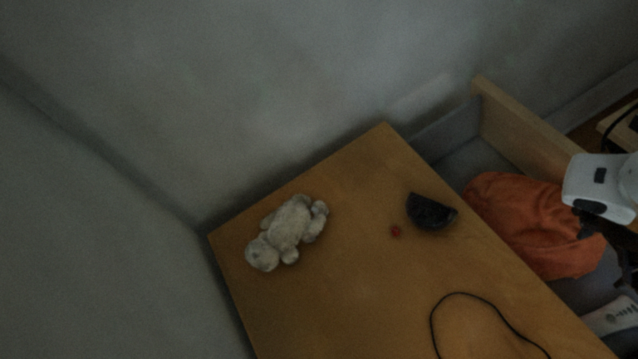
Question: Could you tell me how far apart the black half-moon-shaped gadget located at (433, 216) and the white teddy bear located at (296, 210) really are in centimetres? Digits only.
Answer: 26.1

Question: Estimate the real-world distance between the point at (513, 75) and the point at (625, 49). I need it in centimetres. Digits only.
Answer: 59.3

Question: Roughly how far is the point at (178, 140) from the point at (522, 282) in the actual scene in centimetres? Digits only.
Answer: 67.9

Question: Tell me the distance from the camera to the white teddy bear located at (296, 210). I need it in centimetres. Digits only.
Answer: 77.7

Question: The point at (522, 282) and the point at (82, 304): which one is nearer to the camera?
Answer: point at (82, 304)

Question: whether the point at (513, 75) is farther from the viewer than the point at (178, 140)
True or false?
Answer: true

